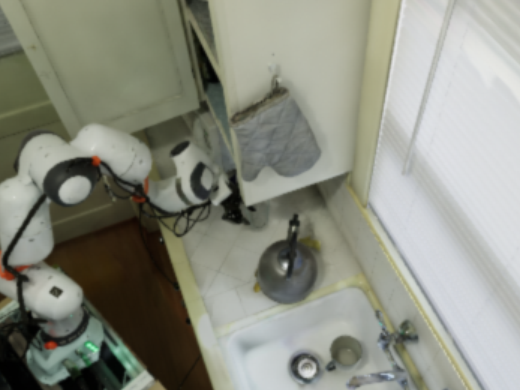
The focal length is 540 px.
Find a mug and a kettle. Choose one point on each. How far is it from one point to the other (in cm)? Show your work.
Mug: at (348, 356), depth ≈ 175.7 cm
Kettle: at (271, 284), depth ≈ 161.4 cm
Offset in the image plane ≈ 35.3 cm
Depth offset = 175.7 − 161.4 = 14.3 cm
Distance = √(offset in the image plane² + depth offset²) = √(35.3² + 14.3²) = 38.1 cm
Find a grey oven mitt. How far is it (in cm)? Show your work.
Pixel: (273, 128)
Edges: (239, 148), (303, 116)
Span in the image = √((303 − 239)² + (148 − 116)²) = 72 px
Physical span ≈ 16.3 cm
Depth = focal length × physical span / span in the image = 540 × 16.3 / 72 = 122.2 cm
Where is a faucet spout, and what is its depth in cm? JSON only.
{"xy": [400, 374], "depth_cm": 138.2}
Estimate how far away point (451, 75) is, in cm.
92.9
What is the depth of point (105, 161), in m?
1.199
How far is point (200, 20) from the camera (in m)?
1.431
